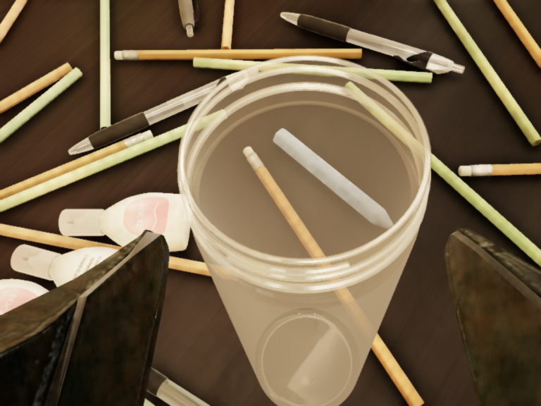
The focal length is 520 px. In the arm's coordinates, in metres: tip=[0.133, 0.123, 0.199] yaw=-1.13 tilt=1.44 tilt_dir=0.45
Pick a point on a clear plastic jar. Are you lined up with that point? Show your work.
Clear plastic jar: pixel (309, 227)
Spot straight below the gripper: (305, 356)
Gap right in the picture ≈ 0.003 m
Gap up in the picture ≈ 0.026 m
Picture right, in the arm's axes = (cos(yaw), sin(yaw)) = (cos(-1.13), sin(-1.13)) = (0.427, -0.904)
Picture up, in the arm's axes = (-sin(yaw), cos(yaw)) = (0.904, 0.427)
Move = gap right × picture right + gap up × picture up = 0.003 × (0.427, -0.904) + 0.026 × (0.904, 0.427) = (0.025, 0.008) m
Goal = tip + move = (0.133, 0.123) + (0.025, 0.008) = (0.158, 0.131) m
Length of the move = √(0.025² + 0.008²) = 0.026 m
Lined up (within 0.02 m)? 0.026 ≥ 0.02, so no
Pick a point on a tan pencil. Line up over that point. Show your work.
Tan pencil: pixel (270, 52)
Spot straight below the gripper: (305, 356)
Gap right in the picture ≈ -0.022 m
Gap up in the picture ≈ 0.220 m
Picture right, in the arm's axes = (cos(yaw), sin(yaw)) = (cos(-1.13), sin(-1.13)) = (0.427, -0.904)
Picture up, in the arm's axes = (-sin(yaw), cos(yaw)) = (0.904, 0.427)
Move = gap right × picture right + gap up × picture up = -0.022 × (0.427, -0.904) + 0.220 × (0.904, 0.427) = (0.189, 0.114) m
Goal = tip + move = (0.133, 0.123) + (0.189, 0.114) = (0.322, 0.237) m
Length of the move = √(0.189² + 0.114²) = 0.221 m
Lined up before the move (within 0.02 m)? 0.221 ≥ 0.02, so no
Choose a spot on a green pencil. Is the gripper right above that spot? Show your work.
Green pencil: pixel (470, 195)
Spot straight below the gripper: (305, 356)
Gap right in the picture ≈ 0.102 m
Gap up in the picture ≈ 0.096 m
Picture right, in the arm's axes = (cos(yaw), sin(yaw)) = (cos(-1.13), sin(-1.13)) = (0.427, -0.904)
Picture up, in the arm's axes = (-sin(yaw), cos(yaw)) = (0.904, 0.427)
Move = gap right × picture right + gap up × picture up = 0.102 × (0.427, -0.904) + 0.096 × (0.904, 0.427) = (0.130, -0.051) m
Goal = tip + move = (0.133, 0.123) + (0.130, -0.051) = (0.263, 0.072) m
Length of the move = √(0.130² + (-0.051)²) = 0.140 m
Lined up (within 0.02 m)? 0.140 ≥ 0.02, so no
